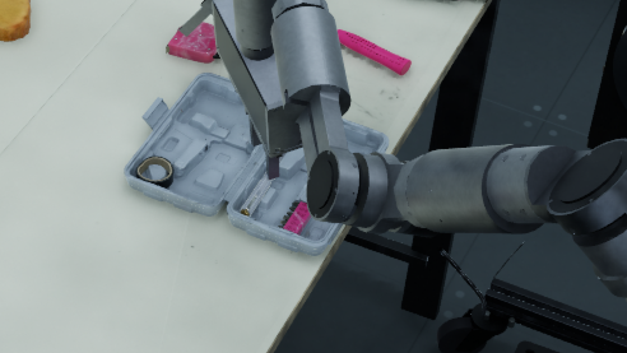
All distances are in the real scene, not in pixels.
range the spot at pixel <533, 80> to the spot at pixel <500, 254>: 0.46 m
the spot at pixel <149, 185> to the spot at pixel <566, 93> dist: 1.45 m
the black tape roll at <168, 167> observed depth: 1.82 m
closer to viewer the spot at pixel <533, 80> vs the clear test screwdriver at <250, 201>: the clear test screwdriver at <250, 201>
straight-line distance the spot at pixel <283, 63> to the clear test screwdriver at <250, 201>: 0.38 m
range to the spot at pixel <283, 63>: 1.42 m
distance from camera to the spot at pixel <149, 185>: 1.78 m
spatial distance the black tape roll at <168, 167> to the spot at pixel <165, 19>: 0.28 m
